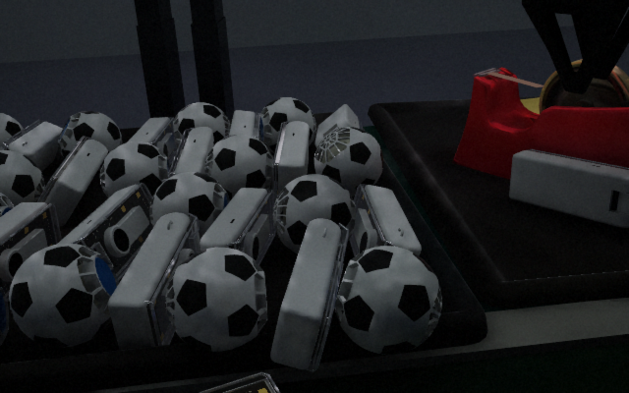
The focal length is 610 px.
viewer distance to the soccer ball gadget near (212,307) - 346mm
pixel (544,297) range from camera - 416mm
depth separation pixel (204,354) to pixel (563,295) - 55mm
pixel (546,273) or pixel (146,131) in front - pixel (546,273)
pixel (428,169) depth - 628mm
